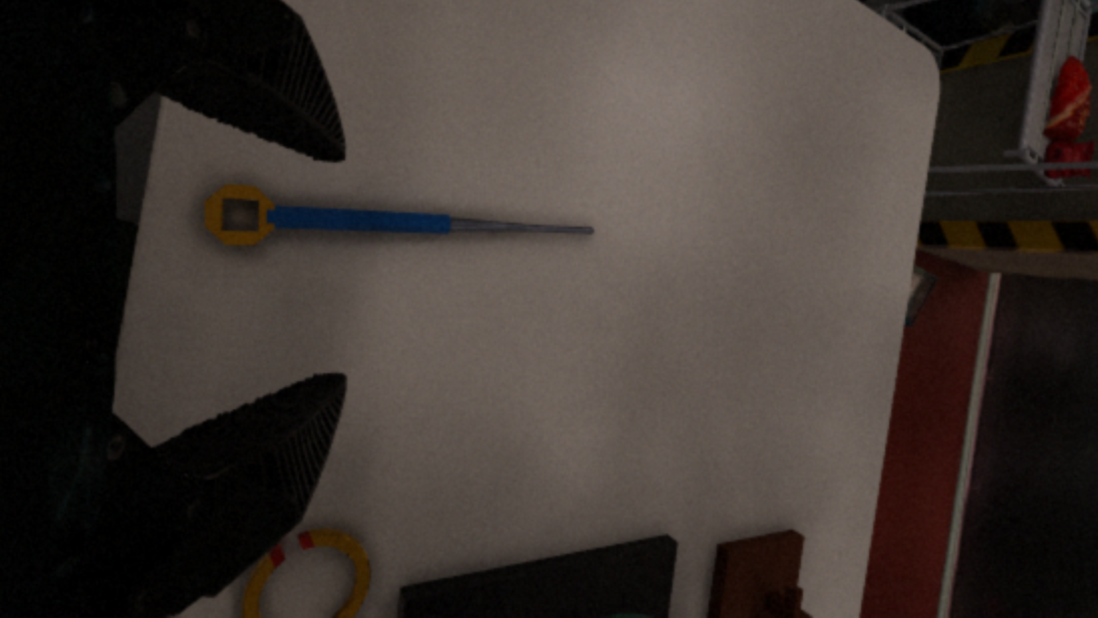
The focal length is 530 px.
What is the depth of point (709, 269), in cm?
38.1
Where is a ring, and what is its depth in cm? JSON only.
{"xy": [328, 534], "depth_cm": 25.8}
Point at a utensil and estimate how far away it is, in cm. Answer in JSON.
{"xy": [314, 221], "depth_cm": 24.2}
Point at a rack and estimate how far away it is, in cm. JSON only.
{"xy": [1052, 43], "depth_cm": 143.0}
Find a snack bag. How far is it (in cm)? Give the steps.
Location: (1072, 101)
Edge pixels: (1061, 142), (1081, 62)
Apparent size = √((1081 - 1061)² + (142 - 62)²) = 82 px
True size ≈ 22.5 cm
Depth = focal length · true size / apparent size = 530 · 22.5 / 82 = 145.4 cm
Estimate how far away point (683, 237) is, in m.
0.366
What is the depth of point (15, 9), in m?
0.060
